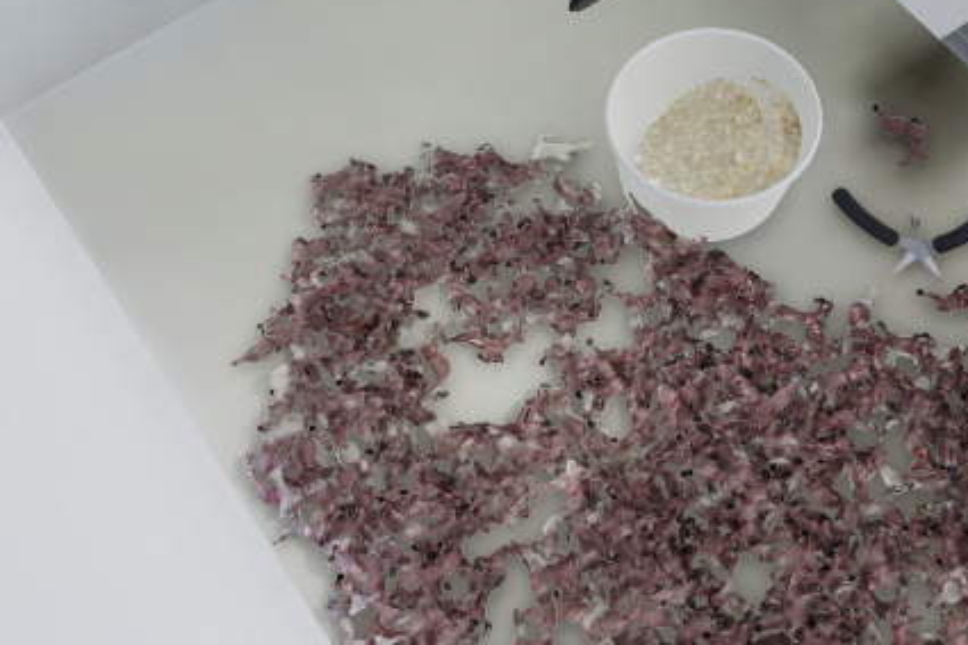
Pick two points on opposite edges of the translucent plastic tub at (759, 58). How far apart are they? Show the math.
Real size ≈ 14.7 cm
Edges: (651, 211), (765, 40)
Size in the image = sqrt((765 - 651)^2 + (211 - 40)^2) = 206 px
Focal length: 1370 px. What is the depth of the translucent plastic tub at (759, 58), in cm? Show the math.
Distance from the camera = focal length * real size / size in the image = 1370 * 14.7 / 206 = 97.8 cm
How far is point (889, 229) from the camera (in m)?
0.95
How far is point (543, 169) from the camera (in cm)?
97.1
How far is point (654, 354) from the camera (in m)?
0.91
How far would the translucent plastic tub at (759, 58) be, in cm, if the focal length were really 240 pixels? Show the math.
Distance from the camera = focal length * real size / size in the image = 240 * 14.7 / 206 = 17.1 cm
